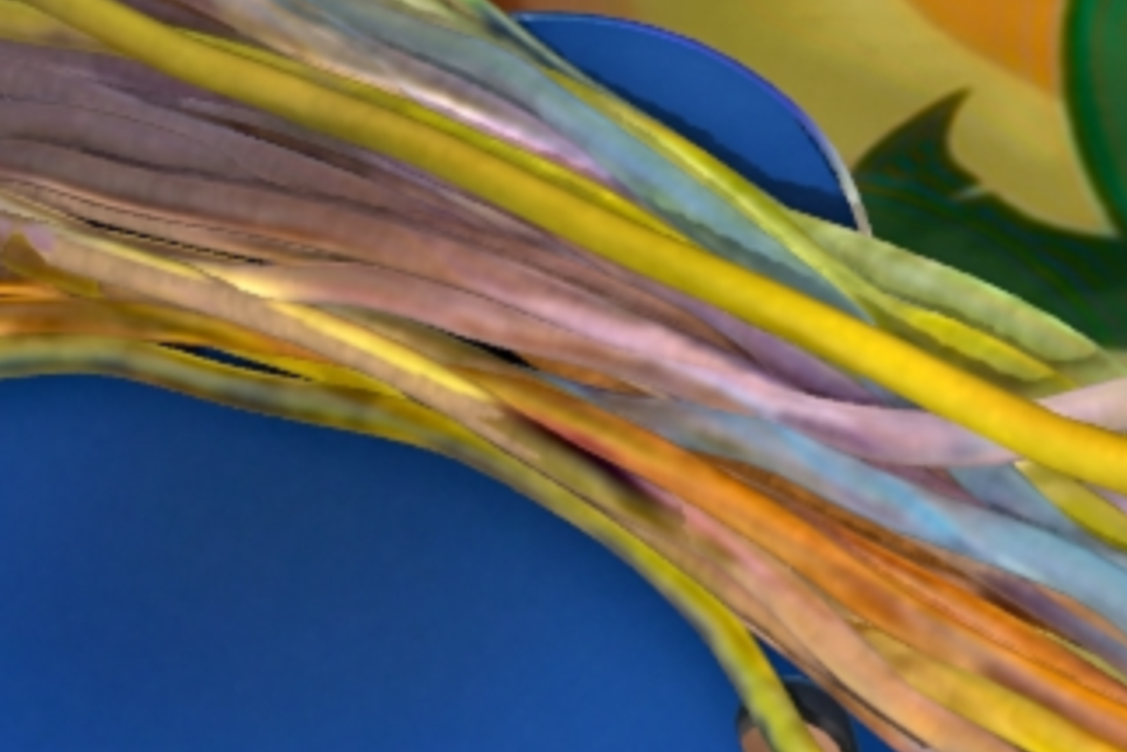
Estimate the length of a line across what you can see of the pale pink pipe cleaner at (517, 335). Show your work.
Actual size ≈ 14.1 cm
Edge pixels: (242, 262), (1007, 465)
Apparent size = √((1007 - 242)² + (465 - 262)²) = 791 px
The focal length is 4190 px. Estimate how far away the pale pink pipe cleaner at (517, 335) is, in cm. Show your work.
Depth = focal length × actual size / apparent size = 4190 × 14.1 / 791 = 74.7 cm
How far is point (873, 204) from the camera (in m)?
1.109
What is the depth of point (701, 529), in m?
0.706
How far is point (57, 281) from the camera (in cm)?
75.8
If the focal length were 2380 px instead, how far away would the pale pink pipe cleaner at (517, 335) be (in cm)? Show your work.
Depth = focal length × actual size / apparent size = 2380 × 14.1 / 791 = 42.4 cm
